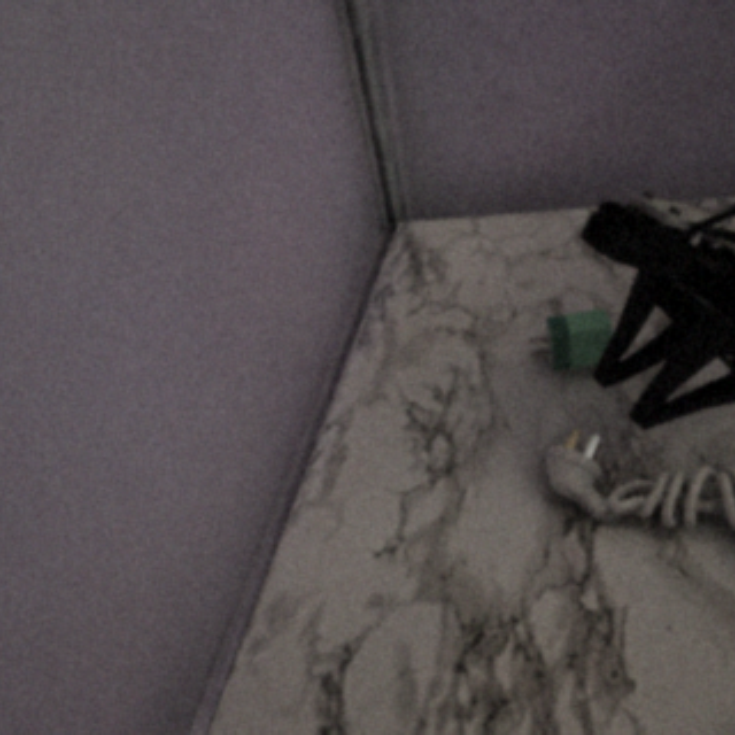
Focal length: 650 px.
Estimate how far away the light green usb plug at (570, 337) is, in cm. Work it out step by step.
Physical size ~ 4.5 cm
Edges: (567, 314), (576, 369)
Size in the image = sqrt((576 - 567)**2 + (369 - 314)**2) = 56 px
Depth = focal length * physical size / size in the image = 650 * 4.5 / 56 = 52.2 cm
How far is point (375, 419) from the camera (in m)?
0.53
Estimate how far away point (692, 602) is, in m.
0.36
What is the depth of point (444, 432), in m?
0.50
